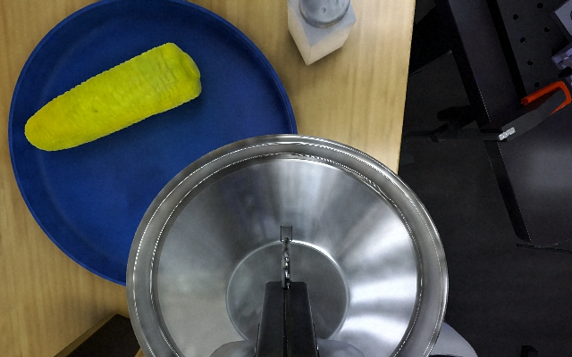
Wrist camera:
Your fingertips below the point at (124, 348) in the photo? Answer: No
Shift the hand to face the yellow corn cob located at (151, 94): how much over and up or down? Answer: Left by 9.8 cm, up by 9.0 cm
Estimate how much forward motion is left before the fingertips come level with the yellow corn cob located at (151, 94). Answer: Roughly 11.7 cm
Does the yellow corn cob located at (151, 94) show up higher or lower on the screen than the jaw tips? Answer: Higher
